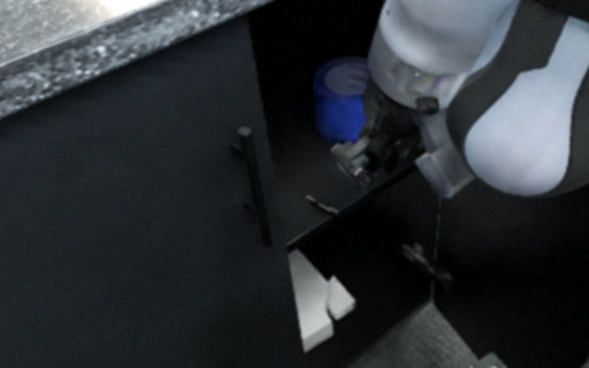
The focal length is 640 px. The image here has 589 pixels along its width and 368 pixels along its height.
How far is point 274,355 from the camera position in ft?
2.83

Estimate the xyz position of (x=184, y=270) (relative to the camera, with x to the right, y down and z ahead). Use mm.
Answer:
(-111, 88, 663)

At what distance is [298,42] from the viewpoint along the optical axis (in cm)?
109.2

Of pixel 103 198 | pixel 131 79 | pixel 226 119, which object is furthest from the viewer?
pixel 226 119

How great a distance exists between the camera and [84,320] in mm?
614

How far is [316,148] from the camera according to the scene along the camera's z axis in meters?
0.92

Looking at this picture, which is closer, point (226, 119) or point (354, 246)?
point (226, 119)

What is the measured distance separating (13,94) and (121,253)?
0.20m

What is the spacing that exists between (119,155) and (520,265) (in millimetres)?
541

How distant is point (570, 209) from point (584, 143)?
0.37 meters

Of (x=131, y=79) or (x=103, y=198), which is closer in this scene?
(x=131, y=79)

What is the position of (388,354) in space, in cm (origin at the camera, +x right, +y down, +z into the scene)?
(17.9, 32.4, 120.4)

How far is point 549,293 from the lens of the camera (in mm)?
786

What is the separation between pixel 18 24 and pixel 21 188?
4.73 inches

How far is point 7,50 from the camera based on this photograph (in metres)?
0.44

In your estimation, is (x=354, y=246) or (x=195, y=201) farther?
(x=354, y=246)

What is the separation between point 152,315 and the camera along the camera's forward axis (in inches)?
26.33

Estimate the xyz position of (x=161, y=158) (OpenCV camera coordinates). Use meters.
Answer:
(-0.113, -0.022, 0.568)

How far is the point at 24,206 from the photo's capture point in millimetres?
512

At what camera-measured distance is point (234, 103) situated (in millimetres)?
585

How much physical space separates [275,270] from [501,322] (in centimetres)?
38.7

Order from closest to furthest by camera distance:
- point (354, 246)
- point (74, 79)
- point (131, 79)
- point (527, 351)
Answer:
point (74, 79)
point (131, 79)
point (527, 351)
point (354, 246)

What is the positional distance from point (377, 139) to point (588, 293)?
34.0 centimetres
